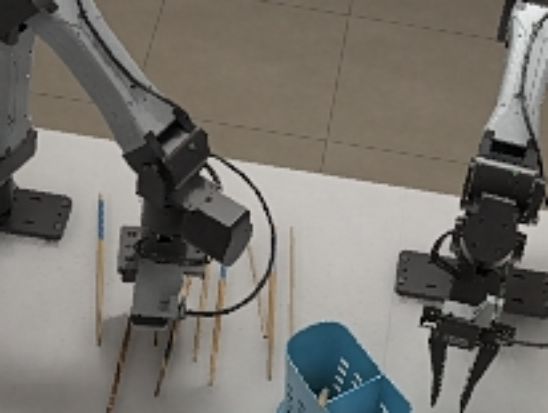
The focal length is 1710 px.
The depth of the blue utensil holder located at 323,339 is 6.4 ft.
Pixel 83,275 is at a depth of 7.0 ft.
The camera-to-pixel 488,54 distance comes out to 12.1 ft.
